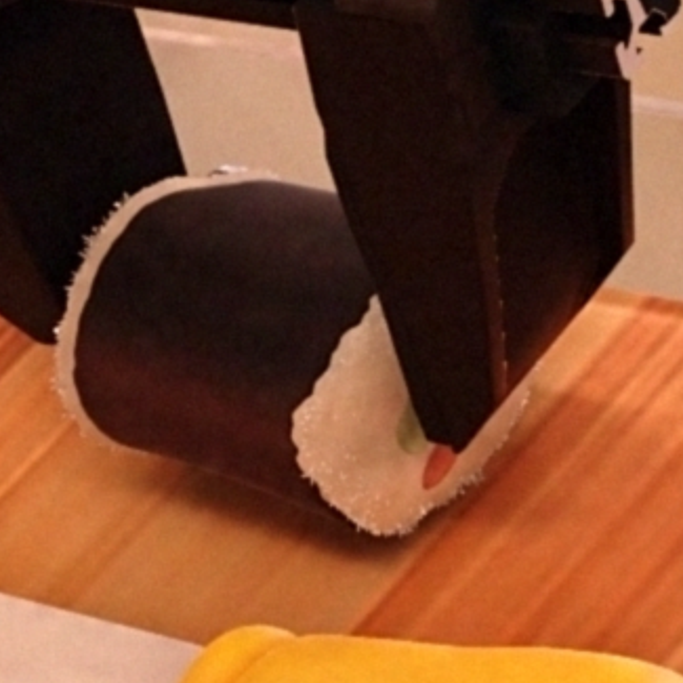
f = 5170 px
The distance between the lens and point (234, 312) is 18.3 inches.
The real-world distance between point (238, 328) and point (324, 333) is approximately 0.3 inches.
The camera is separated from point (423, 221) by 17.3 inches.
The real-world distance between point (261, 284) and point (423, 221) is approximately 1.2 inches.
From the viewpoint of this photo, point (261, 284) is 18.4 inches away.
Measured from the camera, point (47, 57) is 18.7 inches away.
